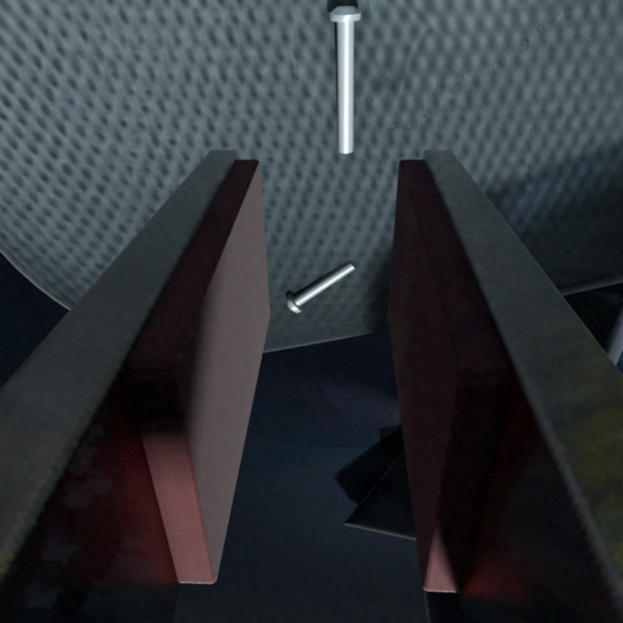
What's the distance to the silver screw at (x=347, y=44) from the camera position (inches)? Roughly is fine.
Roughly 5 in from the viewpoint.
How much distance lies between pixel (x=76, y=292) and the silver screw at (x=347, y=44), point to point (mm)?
I get 115 mm.
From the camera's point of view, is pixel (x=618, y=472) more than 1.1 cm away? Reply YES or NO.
YES.
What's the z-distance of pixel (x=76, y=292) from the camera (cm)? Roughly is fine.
That's 18 cm.
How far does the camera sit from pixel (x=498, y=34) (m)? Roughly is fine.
0.14 m, roughly.
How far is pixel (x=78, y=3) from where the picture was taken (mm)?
It's roughly 136 mm from the lens.
